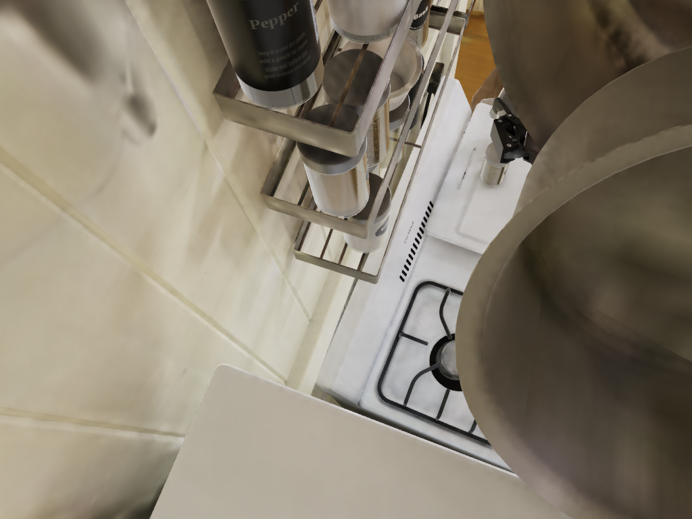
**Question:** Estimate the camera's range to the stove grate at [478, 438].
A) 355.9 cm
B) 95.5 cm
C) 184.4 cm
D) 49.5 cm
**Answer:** B

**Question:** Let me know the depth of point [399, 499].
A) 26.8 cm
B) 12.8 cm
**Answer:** A

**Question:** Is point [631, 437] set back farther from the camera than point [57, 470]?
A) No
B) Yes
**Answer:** A

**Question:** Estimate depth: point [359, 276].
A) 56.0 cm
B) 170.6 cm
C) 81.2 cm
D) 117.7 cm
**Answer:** A

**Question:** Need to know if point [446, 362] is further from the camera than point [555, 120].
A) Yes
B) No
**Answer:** A

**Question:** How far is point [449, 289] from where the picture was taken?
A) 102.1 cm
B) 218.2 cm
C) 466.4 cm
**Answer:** A

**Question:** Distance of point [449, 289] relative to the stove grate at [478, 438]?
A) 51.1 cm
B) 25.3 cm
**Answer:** B

